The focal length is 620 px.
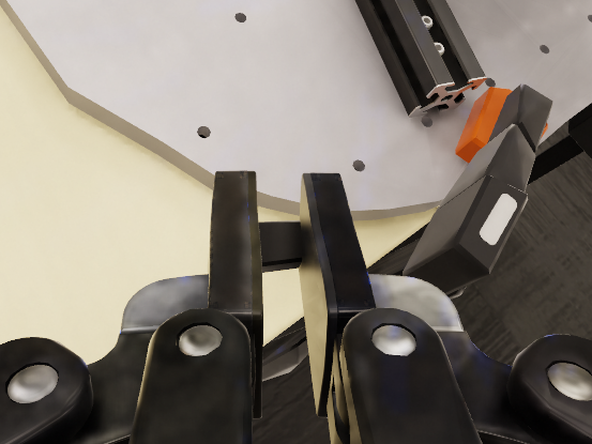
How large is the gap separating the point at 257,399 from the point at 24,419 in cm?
3.5

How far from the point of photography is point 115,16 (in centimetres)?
23.9

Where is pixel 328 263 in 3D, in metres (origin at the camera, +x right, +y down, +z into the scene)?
(0.004, 0.006, 0.091)

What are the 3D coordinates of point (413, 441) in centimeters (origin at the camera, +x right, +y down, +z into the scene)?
(1.1, 2.1, 6.3)

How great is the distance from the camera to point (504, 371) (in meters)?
0.08

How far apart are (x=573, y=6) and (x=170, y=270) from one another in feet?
0.81

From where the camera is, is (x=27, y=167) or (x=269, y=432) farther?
(x=269, y=432)

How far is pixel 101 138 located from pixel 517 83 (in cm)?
18.9

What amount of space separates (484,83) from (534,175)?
0.37 meters

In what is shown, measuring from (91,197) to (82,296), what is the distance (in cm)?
3.7

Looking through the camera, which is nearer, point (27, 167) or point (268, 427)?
point (27, 167)

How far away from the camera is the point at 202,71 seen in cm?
24.2

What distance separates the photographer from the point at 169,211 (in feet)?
0.76

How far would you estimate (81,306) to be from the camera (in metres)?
0.21

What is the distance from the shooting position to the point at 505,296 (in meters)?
1.19

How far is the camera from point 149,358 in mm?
70

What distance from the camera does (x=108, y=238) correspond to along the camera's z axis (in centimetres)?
22.0

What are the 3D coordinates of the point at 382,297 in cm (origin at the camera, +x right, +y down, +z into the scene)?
(1.2, 1.0, 8.9)

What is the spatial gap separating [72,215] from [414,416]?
180 millimetres

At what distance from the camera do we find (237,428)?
0.06 m
